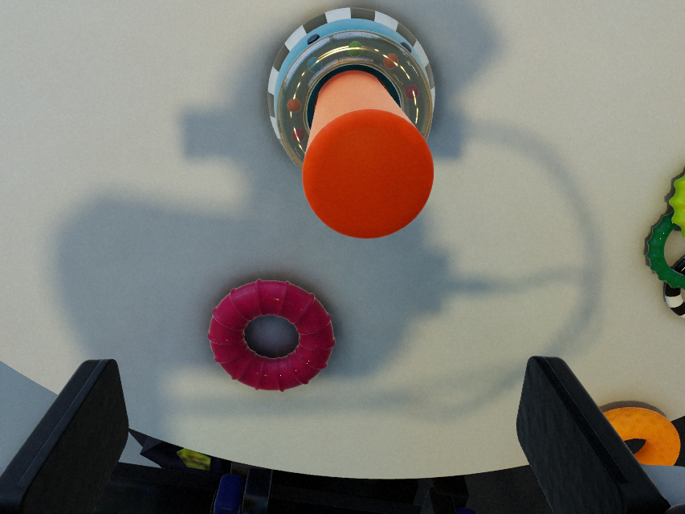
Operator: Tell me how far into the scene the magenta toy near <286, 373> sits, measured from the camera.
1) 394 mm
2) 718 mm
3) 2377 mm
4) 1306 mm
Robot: 1) 394 mm
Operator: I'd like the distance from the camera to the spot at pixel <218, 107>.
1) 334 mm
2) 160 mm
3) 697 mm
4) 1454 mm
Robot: 1) 334 mm
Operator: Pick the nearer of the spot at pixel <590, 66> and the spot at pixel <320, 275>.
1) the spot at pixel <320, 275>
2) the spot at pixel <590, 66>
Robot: 2) the spot at pixel <590, 66>
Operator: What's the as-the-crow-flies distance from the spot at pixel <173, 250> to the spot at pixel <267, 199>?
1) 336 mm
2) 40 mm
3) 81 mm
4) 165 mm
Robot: 3) 81 mm
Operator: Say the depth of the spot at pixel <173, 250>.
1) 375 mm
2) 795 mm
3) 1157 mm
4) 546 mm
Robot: 1) 375 mm
